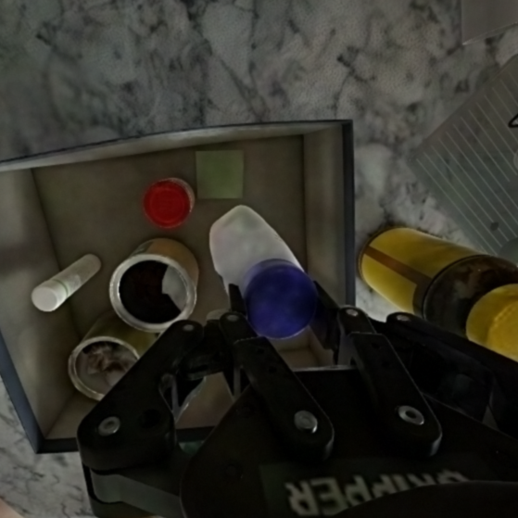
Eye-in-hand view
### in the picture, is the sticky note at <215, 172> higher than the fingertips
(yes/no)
yes

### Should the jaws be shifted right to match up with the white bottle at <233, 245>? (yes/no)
no

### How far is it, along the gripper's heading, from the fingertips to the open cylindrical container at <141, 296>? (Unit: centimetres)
15.5 centimetres

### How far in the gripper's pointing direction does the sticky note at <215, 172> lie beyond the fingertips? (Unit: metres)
0.172 metres

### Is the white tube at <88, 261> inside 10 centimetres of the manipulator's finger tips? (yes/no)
no

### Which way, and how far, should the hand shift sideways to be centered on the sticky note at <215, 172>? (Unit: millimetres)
left: 29 millimetres

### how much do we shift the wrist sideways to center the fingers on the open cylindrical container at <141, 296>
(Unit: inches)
left: 4.6 inches

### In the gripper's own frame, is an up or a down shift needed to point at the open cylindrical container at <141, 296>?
down

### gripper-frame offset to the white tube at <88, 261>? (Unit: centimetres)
left: 17.1 centimetres, down: 2.9 centimetres and forward: 15.5 centimetres

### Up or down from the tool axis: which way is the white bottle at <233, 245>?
up

